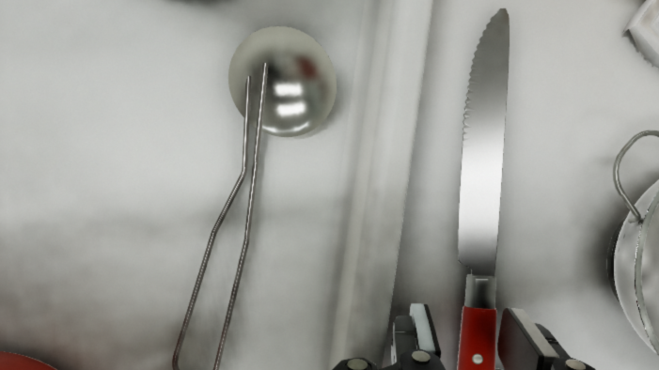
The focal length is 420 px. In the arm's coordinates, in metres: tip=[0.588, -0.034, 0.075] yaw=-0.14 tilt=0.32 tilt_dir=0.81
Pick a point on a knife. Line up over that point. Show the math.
Knife: at (474, 196)
Going straight down, the gripper lands at: (447, 319)
Gap right in the picture ≈ 0.007 m
Gap up in the picture ≈ 0.053 m
Picture right, in the arm's axes = (cos(yaw), sin(yaw)) = (cos(-0.14), sin(-0.14)) = (0.990, -0.140)
Picture up, in the arm's axes = (-sin(yaw), cos(yaw)) = (0.140, 0.990)
Move = gap right × picture right + gap up × picture up = 0.007 × (0.990, -0.140) + 0.053 × (0.140, 0.990) = (0.014, 0.051) m
Goal = tip + move = (0.588, -0.034) + (0.014, 0.051) = (0.602, 0.017) m
Length of the move = √(0.014² + 0.051²) = 0.053 m
Already lined up (within 0.02 m)? 0.053 ≥ 0.02, so no
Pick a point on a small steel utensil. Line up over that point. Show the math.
Small steel utensil: at (298, 84)
Going straight down, the gripper lands at: (447, 319)
Gap right in the picture ≈ -0.067 m
Gap up in the picture ≈ 0.090 m
Picture right, in the arm's axes = (cos(yaw), sin(yaw)) = (cos(-0.14), sin(-0.14)) = (0.990, -0.140)
Picture up, in the arm's axes = (-sin(yaw), cos(yaw)) = (0.140, 0.990)
Move = gap right × picture right + gap up × picture up = -0.067 × (0.990, -0.140) + 0.090 × (0.140, 0.990) = (-0.054, 0.098) m
Goal = tip + move = (0.588, -0.034) + (-0.054, 0.098) = (0.534, 0.064) m
Length of the move = √((-0.054)² + 0.098²) = 0.112 m
Already lined up (within 0.02 m)? 0.112 ≥ 0.02, so no
